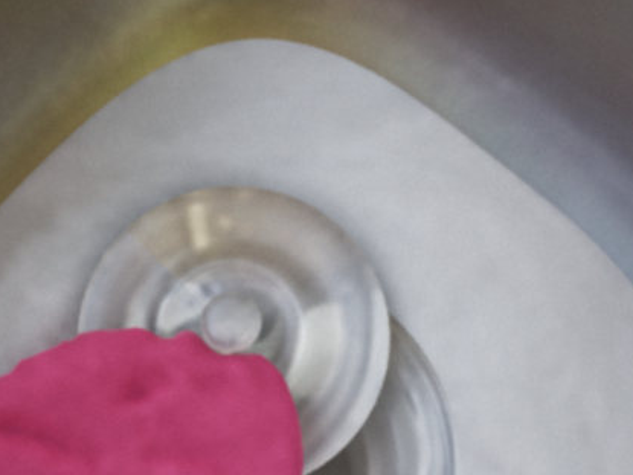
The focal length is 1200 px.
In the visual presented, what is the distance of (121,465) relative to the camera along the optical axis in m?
0.292

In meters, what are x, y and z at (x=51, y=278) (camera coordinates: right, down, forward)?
(-0.075, 0.012, 0.337)

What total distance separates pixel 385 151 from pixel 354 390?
0.071 m

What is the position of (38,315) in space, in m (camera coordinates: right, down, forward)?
(-0.078, 0.022, 0.335)

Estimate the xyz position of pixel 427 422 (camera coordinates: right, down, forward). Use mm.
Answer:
(31, 52, 333)

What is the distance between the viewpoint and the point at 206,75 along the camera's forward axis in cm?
35.2

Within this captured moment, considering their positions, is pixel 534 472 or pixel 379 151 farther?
pixel 379 151

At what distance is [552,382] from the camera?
0.332 metres

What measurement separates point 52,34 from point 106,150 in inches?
1.39

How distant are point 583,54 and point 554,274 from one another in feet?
0.205

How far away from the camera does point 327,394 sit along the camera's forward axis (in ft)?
1.065

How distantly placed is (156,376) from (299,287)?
0.052 metres

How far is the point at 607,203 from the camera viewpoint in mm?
339

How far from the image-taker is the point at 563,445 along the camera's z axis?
12.88 inches

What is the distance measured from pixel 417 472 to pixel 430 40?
4.83 inches

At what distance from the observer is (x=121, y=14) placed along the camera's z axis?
1.136ft

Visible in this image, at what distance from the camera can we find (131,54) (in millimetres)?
350

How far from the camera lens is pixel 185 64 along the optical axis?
352 millimetres
